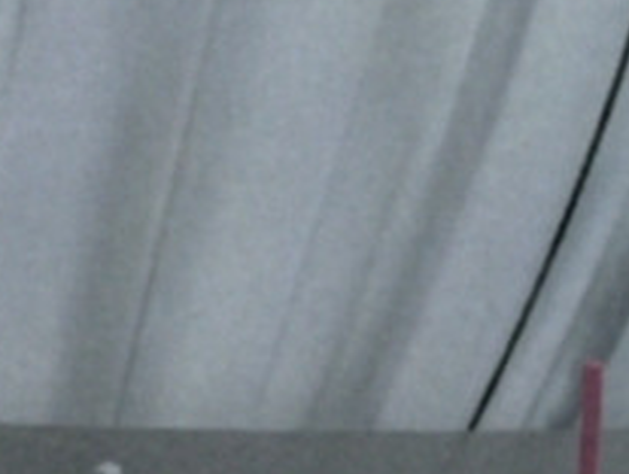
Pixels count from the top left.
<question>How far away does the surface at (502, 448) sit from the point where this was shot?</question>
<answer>636 mm</answer>
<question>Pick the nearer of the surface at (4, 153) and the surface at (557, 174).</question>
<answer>The surface at (4, 153)</answer>
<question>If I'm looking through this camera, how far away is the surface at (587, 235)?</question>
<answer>653 mm</answer>
